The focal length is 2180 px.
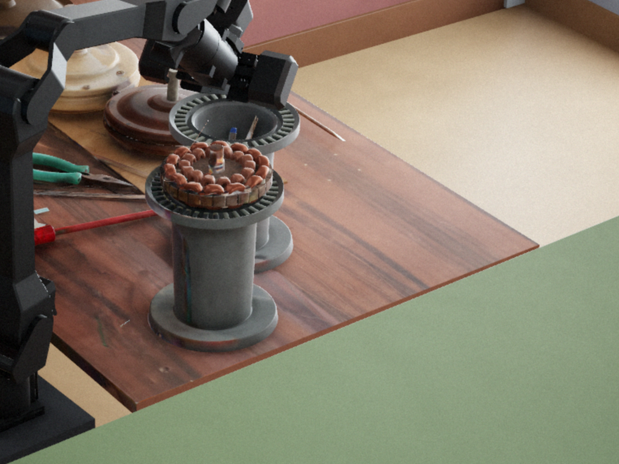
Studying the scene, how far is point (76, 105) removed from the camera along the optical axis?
295.0 cm

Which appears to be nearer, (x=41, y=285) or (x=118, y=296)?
(x=41, y=285)

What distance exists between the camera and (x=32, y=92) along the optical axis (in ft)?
7.143

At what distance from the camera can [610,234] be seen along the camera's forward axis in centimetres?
216.8

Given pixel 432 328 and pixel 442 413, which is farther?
pixel 432 328

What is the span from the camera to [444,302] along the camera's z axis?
6.700 feet

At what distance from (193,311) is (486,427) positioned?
699mm

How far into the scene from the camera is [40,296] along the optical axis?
7.568ft

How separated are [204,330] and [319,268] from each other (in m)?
0.212

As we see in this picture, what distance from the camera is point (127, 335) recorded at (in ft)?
8.239

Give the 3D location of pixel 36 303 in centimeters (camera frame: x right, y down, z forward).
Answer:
(-28.9, 7.6, 230.1)

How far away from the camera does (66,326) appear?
2524mm

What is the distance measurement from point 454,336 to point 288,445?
0.236 metres

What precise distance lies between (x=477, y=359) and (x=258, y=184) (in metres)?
0.537

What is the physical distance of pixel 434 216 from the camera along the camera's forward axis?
2.775m

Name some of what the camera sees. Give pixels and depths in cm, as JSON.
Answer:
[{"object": "long red handled screwdriver", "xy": [45, 232], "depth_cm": 267.0}, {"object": "green handled pliers", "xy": [81, 170], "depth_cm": 282.8}, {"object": "copper wound armature", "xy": [238, 174], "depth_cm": 242.5}]

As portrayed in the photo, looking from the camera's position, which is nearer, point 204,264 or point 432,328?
point 432,328

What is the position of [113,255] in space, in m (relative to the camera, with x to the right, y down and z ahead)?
(-0.239, 0.028, 2.667)
